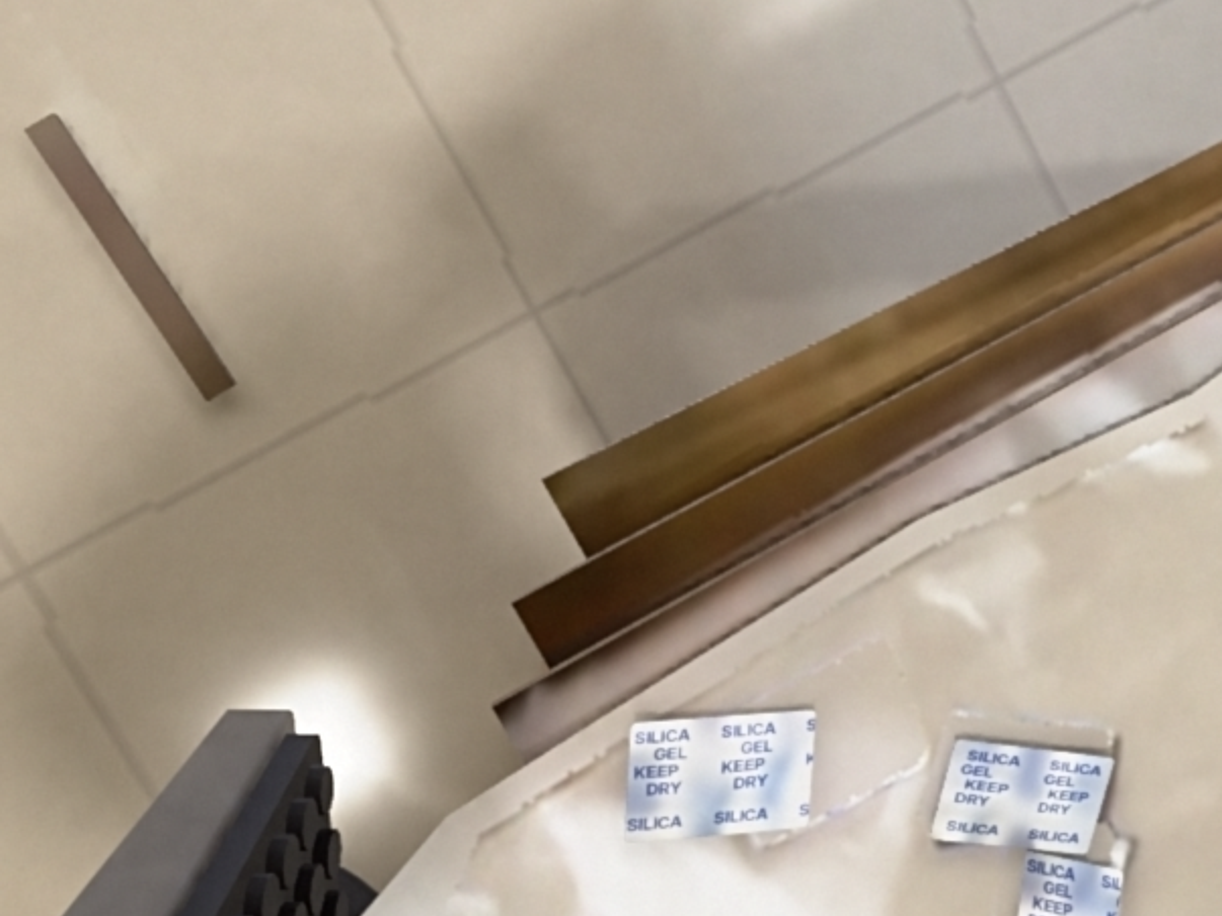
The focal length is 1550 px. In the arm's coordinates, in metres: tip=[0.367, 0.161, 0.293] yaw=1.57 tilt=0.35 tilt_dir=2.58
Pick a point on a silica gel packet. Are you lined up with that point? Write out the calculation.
Silica gel packet: pixel (688, 777)
Where the gripper would land: (571, 496)
Gap right in the image ≈ 0.025 m
Gap up in the image ≈ -0.064 m
Image right, in the arm's axes = (cos(yaw), sin(yaw)) = (cos(1.57), sin(1.57)) = (0.001, 1.000)
Image up, in the arm's axes = (-sin(yaw), cos(yaw)) = (-1.000, 0.001)
Move = gap right * image right + gap up * image up = 0.025 * (0.001, 1.000) + (-0.064) * (-1.000, 0.001) = (0.064, 0.025) m
New position = tip + move = (0.367, 0.161) + (0.064, 0.025) = (0.431, 0.186) m
Length of the move = sqrt(0.064^2 + 0.025^2) = 0.069 m
Lined up (within 0.02 m)? 0.069 >= 0.02, so no
